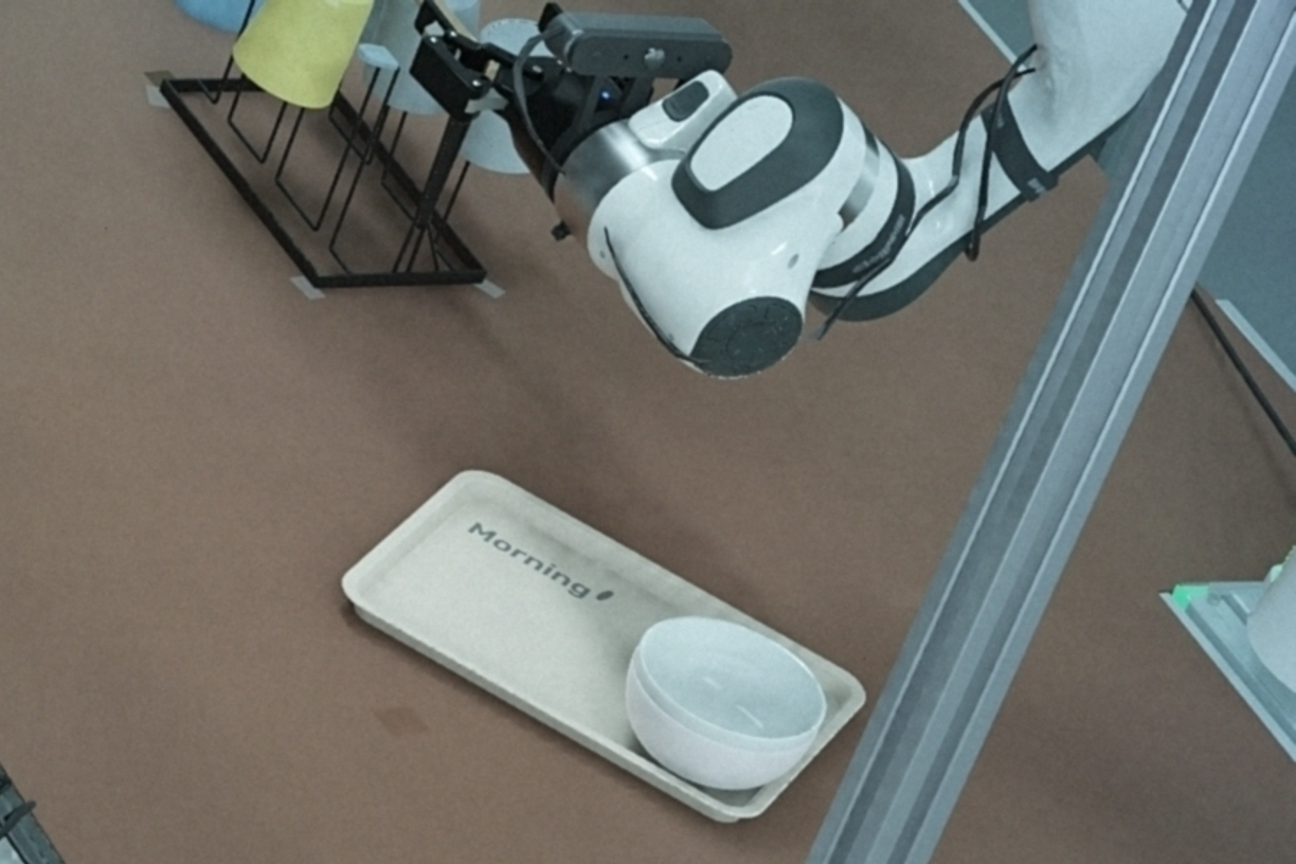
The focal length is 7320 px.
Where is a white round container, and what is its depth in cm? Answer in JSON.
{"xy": [723, 717], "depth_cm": 448.3}
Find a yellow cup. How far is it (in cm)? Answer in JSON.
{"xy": [316, 36], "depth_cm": 477.6}
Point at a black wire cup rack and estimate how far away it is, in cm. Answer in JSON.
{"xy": [444, 154], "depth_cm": 476.6}
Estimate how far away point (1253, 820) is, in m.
4.624
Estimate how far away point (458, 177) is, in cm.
496.5
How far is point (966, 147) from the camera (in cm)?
446.4
